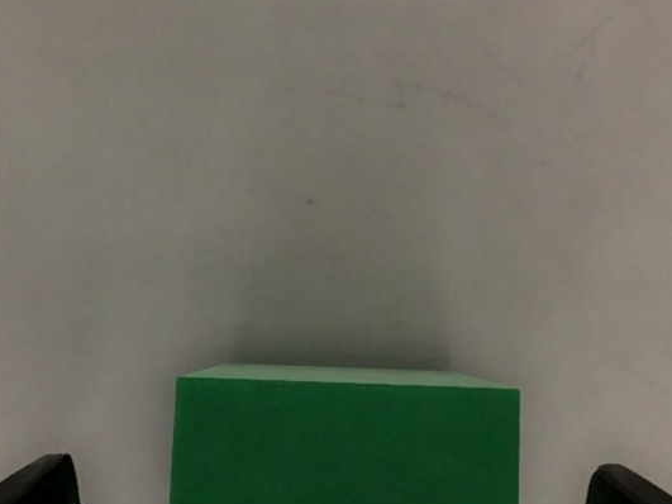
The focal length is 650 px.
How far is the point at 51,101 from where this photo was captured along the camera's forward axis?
5.86 inches

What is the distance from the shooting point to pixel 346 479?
91 millimetres

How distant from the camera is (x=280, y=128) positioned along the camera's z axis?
0.150 m

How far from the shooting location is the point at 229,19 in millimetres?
153

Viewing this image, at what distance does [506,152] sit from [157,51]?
8.3 cm

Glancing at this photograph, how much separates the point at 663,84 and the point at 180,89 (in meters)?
0.112

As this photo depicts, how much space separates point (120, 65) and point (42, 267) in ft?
0.161

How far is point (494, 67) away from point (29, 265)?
0.114 metres

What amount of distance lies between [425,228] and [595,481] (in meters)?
0.063

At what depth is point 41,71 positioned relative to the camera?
0.491 ft

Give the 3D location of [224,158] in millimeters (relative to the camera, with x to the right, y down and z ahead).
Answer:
(-25, -21, 148)

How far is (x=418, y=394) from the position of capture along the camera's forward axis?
93 mm

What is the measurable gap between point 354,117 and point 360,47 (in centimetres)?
1.7

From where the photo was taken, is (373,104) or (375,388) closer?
(375,388)

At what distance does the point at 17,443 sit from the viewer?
0.139 m

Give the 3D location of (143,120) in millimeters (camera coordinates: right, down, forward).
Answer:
(-43, -30, 149)

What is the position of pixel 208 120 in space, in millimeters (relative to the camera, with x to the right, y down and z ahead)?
(-29, -30, 149)

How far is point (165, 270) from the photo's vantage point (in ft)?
0.474

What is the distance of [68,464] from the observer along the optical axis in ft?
0.354

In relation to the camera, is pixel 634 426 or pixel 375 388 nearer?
pixel 375 388
